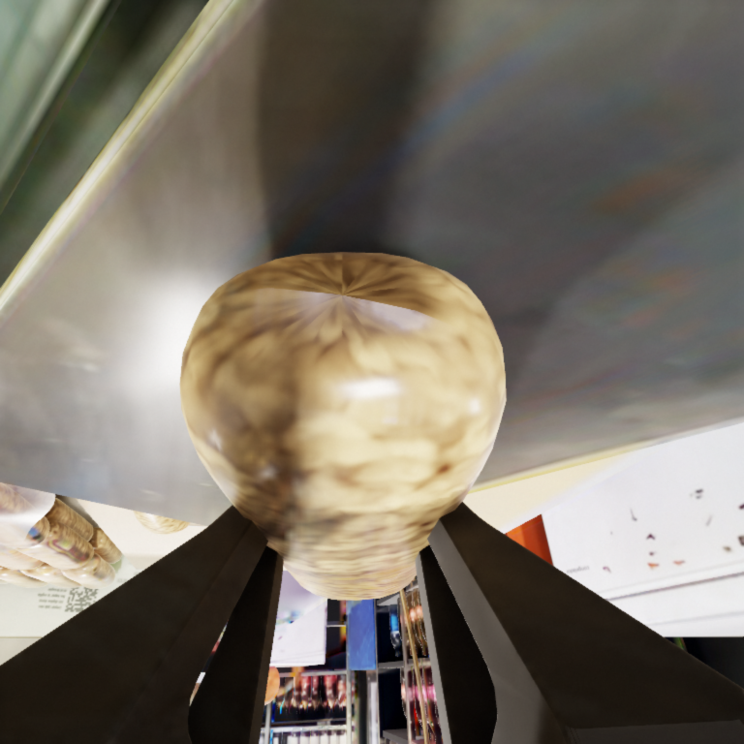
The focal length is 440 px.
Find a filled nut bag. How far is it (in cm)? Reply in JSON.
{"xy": [337, 460], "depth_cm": 5.3}
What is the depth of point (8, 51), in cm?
7.7
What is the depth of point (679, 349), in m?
0.108
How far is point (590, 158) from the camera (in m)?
0.067
